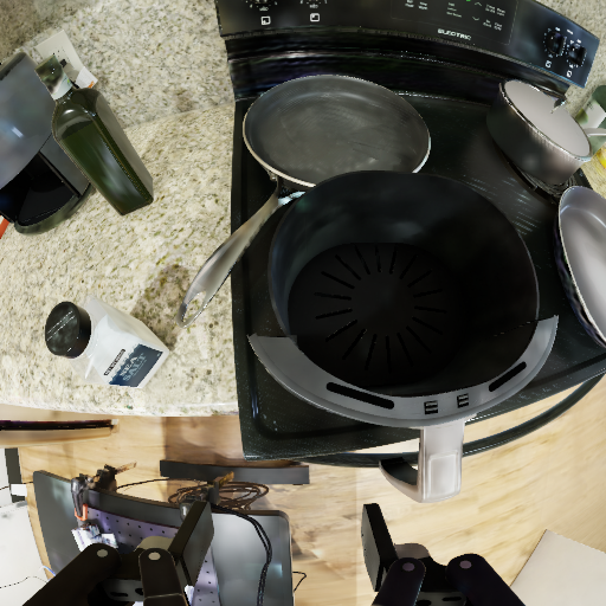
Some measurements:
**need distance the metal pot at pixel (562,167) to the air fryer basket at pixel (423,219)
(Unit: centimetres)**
36.6cm.

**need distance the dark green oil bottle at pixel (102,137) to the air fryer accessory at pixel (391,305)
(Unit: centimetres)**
42.6cm.

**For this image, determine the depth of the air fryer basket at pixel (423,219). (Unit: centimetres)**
28.3cm.

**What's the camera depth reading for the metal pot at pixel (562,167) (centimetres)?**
34.5cm.

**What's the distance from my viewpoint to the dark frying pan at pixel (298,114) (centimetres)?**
43.2cm.

